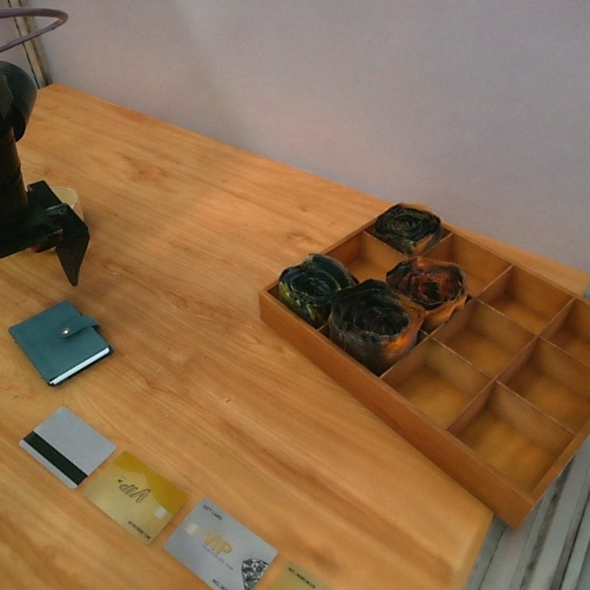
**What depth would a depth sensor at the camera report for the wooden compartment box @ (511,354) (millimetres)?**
607

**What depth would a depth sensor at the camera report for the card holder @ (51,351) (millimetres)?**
601

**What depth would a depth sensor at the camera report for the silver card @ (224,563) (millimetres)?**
452

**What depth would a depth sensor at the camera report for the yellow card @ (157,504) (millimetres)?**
489

